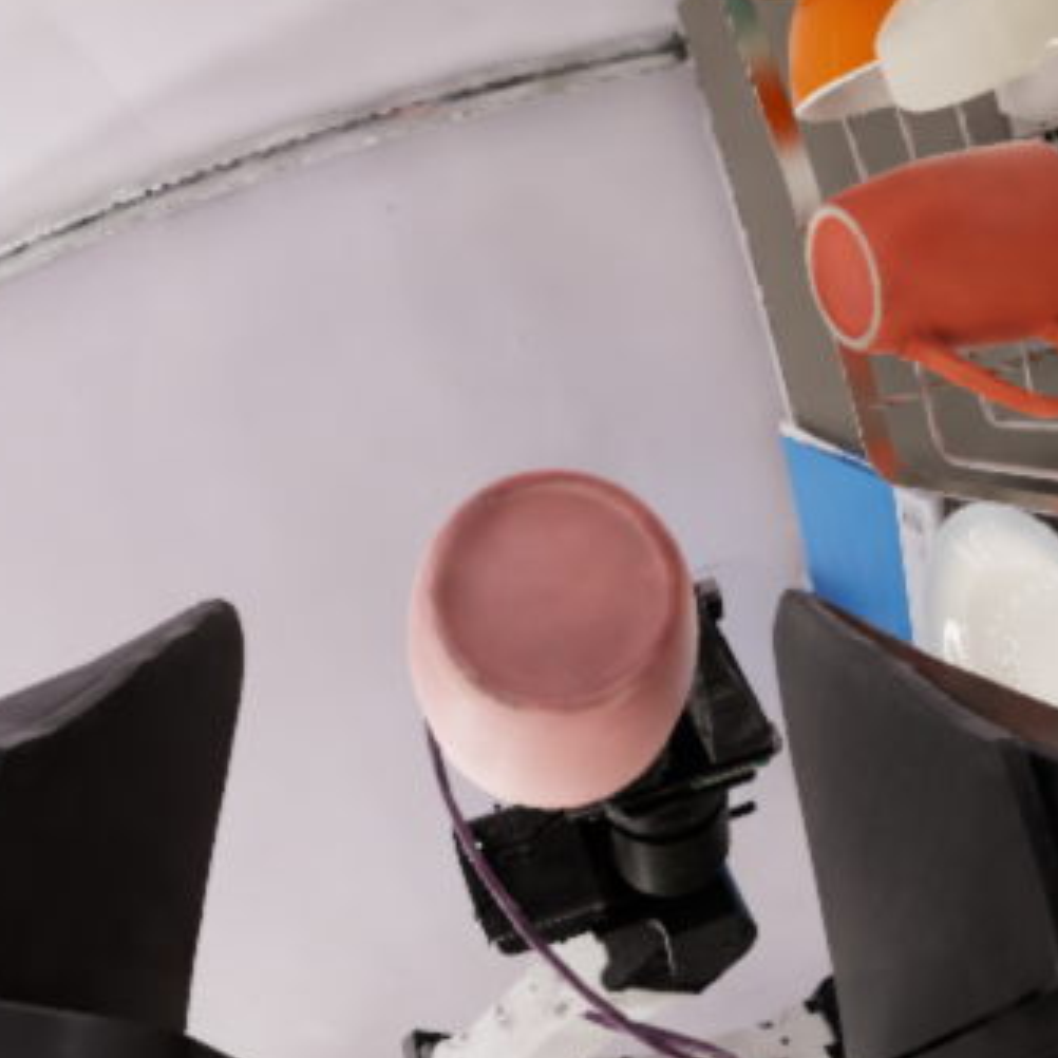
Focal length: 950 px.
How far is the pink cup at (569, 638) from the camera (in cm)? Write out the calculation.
Real size ≈ 5.8 cm
Edge pixels: (409, 638), (696, 638)
Apparent size = 696 − 409 = 287 px
Depth = focal length × real size ÷ apparent size = 950 × 5.8 ÷ 287 = 19.2 cm
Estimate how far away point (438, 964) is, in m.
0.917
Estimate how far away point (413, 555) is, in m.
0.831
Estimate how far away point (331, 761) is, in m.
0.859
